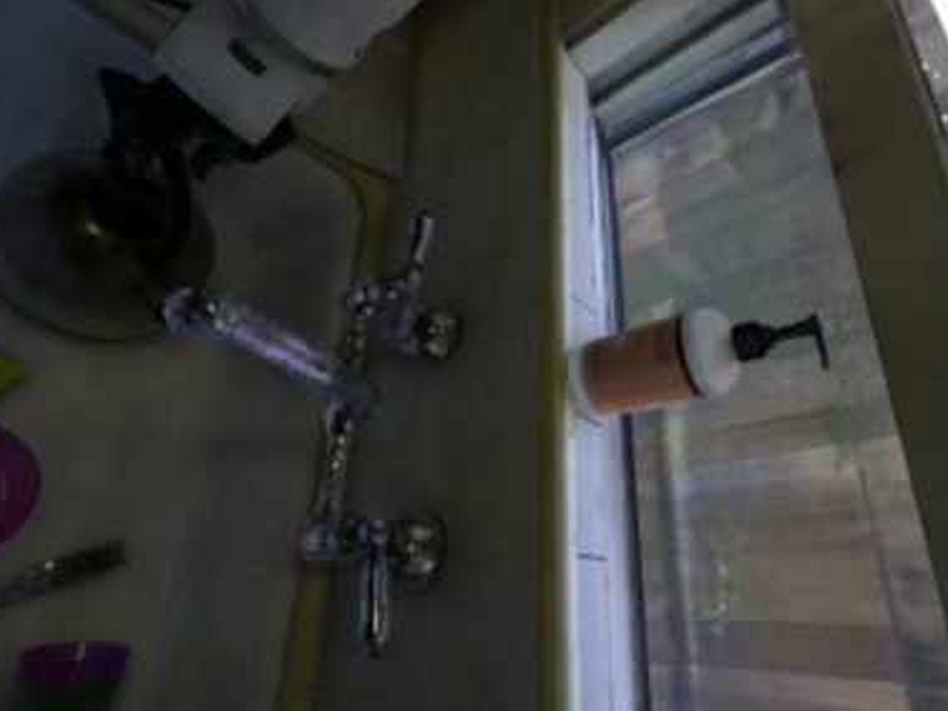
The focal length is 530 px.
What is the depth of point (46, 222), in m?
0.462
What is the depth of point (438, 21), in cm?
79.9
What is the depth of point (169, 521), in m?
0.571
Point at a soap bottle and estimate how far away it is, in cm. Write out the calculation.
Pixel: (697, 345)
Opposite edges: (571, 387), (731, 345)
Apparent size = √((731 − 571)² + (387 − 345)²) = 165 px
True size ≈ 12.4 cm
Distance from the camera = focal length × true size ÷ apparent size = 530 × 12.4 ÷ 165 = 39.8 cm
